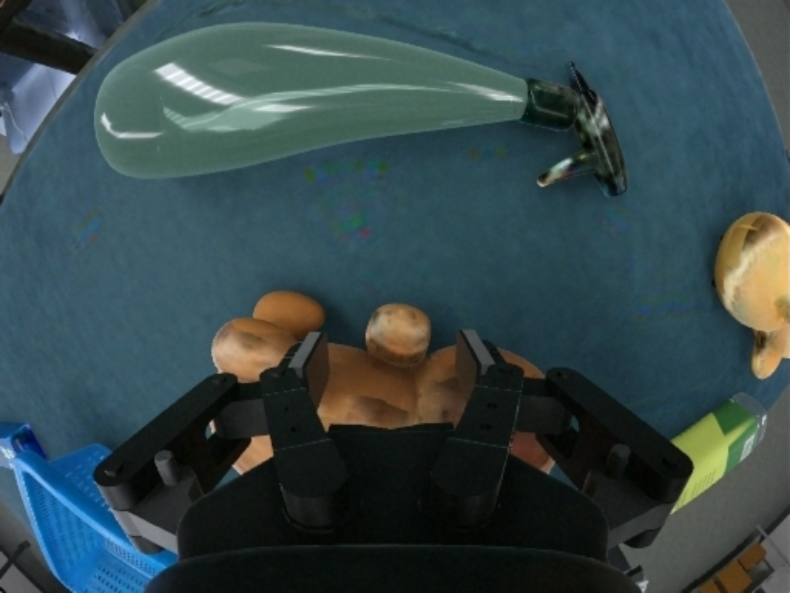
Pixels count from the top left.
[request] Lining up with the green spray bottle located at x=287, y=108 — what's the left/right and up/down move for the gripper? Reply in plain English.
[reply] 4.6 cm to the left and 10.7 cm up to line up with the green spray bottle located at x=287, y=108.
[request] What is the projected distance from the fingertips to pixel x=438, y=394 along the approach direction? Tell me briefly.
[reply] 0.5 cm forward.
[request] Along the direction of approach, how far does the green spray bottle located at x=287, y=108 lie ahead of the tips? Tell me briefly.
[reply] 1.7 cm from the fingertips.
